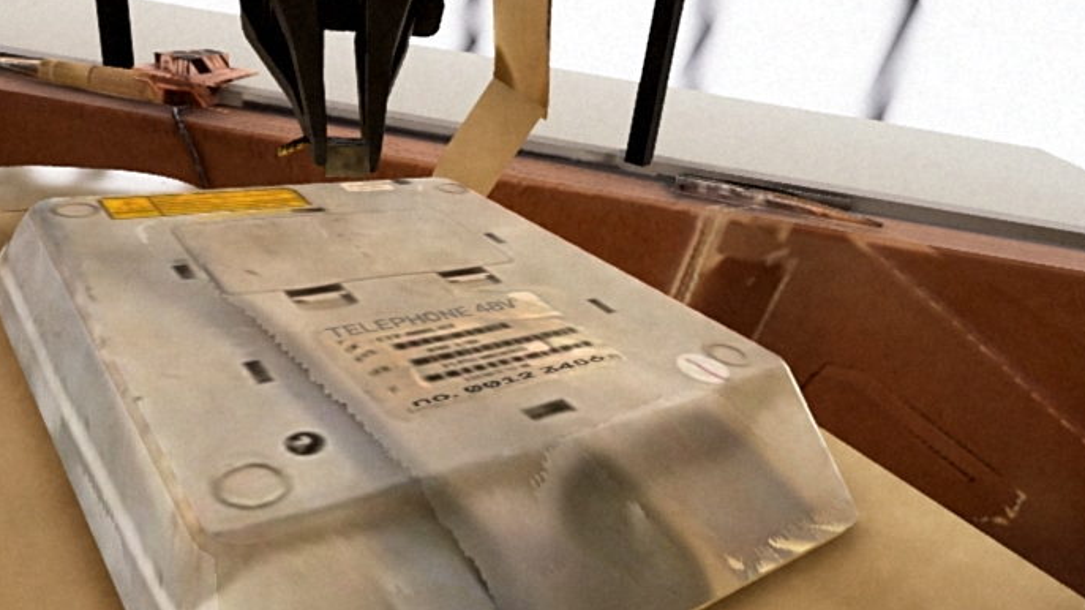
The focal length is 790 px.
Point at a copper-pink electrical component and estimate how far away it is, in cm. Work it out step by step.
Pixel: (174, 70)
Edges: (194, 49), (198, 108)
Size in the image = sqrt((198 - 194)^2 + (108 - 49)^2) = 59 px
True size: about 5.7 cm
Distance from the camera = focal length * true size / size in the image = 790 * 5.7 / 59 = 76.3 cm
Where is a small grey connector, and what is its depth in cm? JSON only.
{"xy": [348, 163], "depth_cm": 25.1}
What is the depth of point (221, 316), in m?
0.208
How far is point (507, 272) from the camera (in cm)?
26.4
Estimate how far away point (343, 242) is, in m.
0.266
